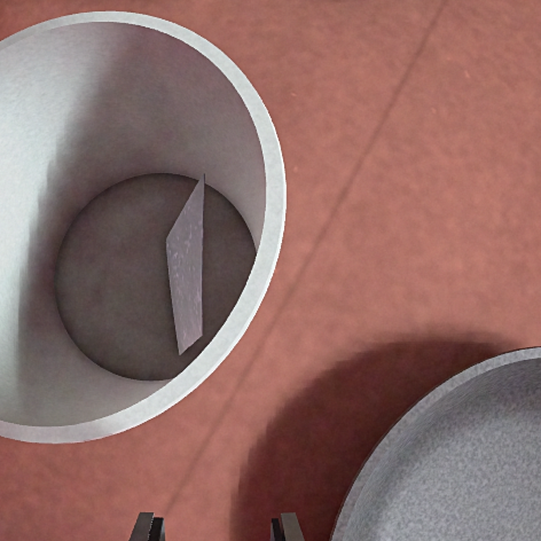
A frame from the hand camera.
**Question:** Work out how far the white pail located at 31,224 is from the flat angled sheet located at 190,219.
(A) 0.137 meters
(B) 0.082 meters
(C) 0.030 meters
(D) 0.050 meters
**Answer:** A

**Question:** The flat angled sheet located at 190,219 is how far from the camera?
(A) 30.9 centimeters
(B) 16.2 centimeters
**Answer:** A

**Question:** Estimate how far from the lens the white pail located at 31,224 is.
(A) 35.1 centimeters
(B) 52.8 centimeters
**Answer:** A

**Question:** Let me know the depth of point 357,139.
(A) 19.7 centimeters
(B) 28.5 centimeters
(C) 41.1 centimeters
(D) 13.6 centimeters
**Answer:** C

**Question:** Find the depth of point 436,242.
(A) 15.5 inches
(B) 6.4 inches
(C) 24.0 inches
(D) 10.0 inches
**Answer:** A

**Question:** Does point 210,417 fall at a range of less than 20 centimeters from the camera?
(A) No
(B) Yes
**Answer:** A

